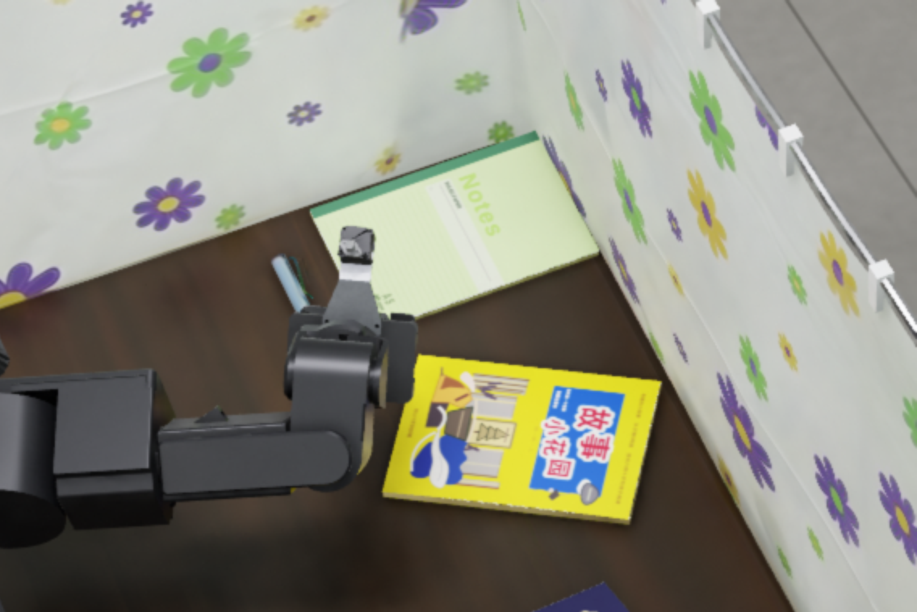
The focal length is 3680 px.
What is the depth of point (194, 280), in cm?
317.6
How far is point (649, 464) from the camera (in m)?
3.03
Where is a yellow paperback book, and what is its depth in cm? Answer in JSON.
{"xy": [473, 419], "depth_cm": 305.1}
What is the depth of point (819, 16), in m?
4.31
